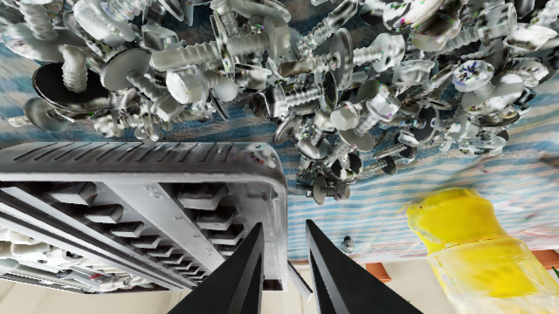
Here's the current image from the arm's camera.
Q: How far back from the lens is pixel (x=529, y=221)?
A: Maybe 7.2 in.
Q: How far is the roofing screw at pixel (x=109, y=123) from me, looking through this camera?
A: 2.1 in, roughly.
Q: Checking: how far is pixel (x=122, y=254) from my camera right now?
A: I'd say 5.4 in.
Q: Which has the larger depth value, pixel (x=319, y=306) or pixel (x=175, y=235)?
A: Pixel (x=175, y=235) sits farther back.
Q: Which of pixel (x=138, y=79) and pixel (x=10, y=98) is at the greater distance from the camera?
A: Pixel (x=10, y=98) is the farther one.
